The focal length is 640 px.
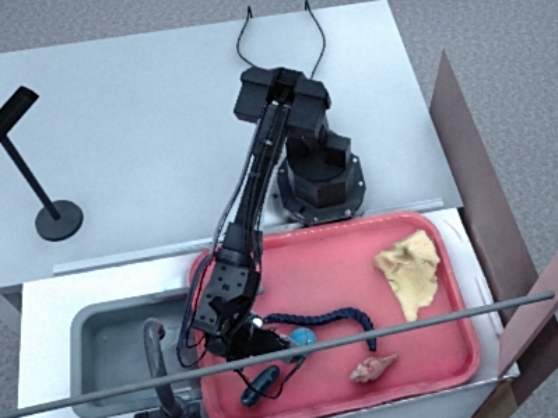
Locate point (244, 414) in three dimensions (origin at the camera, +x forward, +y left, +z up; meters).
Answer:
(0.919, 0.049, -0.293)

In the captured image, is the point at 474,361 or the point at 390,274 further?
the point at 390,274

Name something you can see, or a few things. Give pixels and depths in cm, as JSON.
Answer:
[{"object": "yellow cloth", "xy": [411, 281], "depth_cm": 100.6}, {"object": "dark blue twisted cord", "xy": [350, 313], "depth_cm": 97.4}]

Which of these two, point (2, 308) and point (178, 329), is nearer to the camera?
point (178, 329)

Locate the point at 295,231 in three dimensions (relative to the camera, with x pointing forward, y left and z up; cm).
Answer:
(105.4, -2.8, -3.7)

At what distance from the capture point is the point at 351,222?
1.056 meters

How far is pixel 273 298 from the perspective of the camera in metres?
1.010

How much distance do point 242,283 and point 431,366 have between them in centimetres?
38.3

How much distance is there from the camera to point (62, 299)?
1036mm

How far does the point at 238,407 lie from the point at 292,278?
0.707 ft

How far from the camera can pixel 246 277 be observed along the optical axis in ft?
2.318

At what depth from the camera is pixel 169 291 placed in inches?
40.53

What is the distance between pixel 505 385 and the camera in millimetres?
970

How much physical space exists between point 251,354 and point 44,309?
0.397m

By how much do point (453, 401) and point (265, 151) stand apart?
570 millimetres

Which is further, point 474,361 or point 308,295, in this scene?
point 308,295

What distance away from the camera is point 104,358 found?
104.2 centimetres

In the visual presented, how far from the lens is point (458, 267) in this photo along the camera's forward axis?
1026 mm
